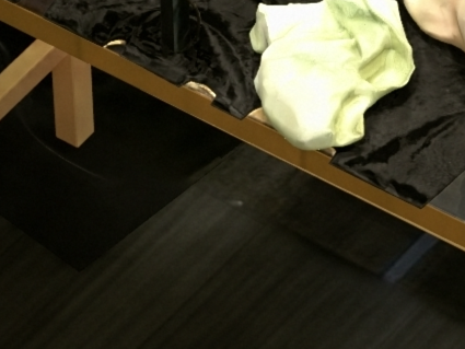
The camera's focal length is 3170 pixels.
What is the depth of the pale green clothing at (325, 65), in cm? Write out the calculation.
True size ≈ 16.7 cm
Endpoints: (256, 89), (406, 39)
Size in pixels = √((406 − 256)² + (89 − 39)²) = 158 px
Distance from the camera = focal length × true size ÷ size in pixels = 3170 × 16.7 ÷ 158 = 335.1 cm
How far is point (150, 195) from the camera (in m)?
4.400
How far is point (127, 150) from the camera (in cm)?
446.1
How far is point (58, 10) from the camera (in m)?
3.389
